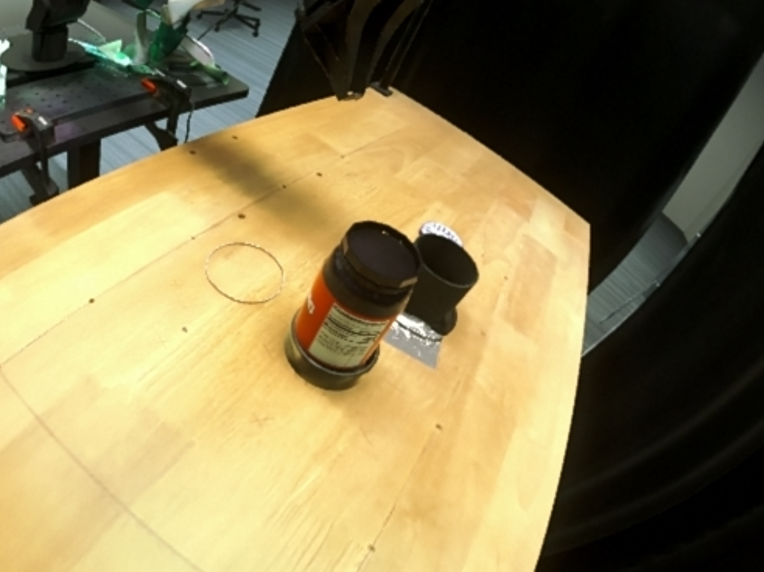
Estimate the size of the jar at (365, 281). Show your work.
Physical size: about 12.5 cm
Edge pixels: (311, 360), (401, 231)
Size in the image = sqrt((401 - 311)^2 + (360 - 231)^2) = 157 px
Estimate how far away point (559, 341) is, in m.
0.545
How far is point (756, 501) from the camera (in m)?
0.355
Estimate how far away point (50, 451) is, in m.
0.243
